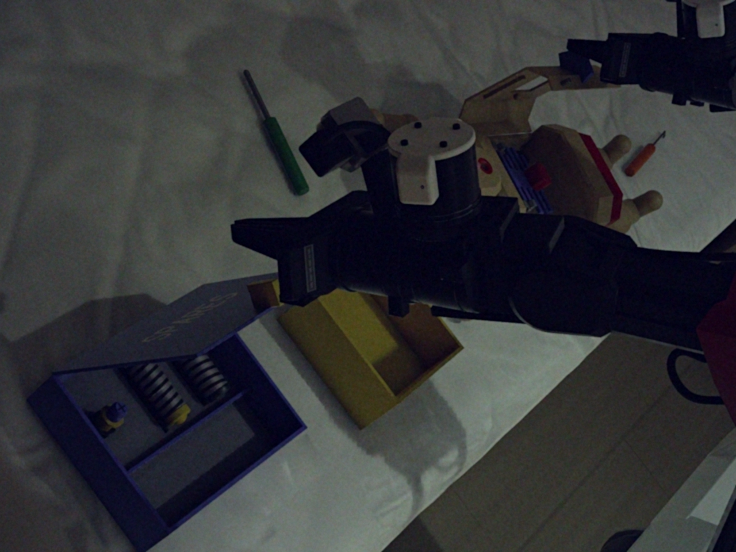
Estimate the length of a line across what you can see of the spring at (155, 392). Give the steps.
Physical size ≈ 2.3 cm
Endpoints: (147, 398), (170, 382)
Size in the image = √((170 − 147)² + (398 − 382)²) = 28 px
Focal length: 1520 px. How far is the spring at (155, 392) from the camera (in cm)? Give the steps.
Depth = focal length × physical size / size in the image = 1520 × 2.3 / 28 = 124.9 cm
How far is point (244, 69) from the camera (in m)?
1.540
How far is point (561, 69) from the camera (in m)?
1.604
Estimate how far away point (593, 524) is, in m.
2.486
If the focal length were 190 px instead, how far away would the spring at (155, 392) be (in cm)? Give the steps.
Depth = focal length × physical size / size in the image = 190 × 2.3 / 28 = 15.6 cm
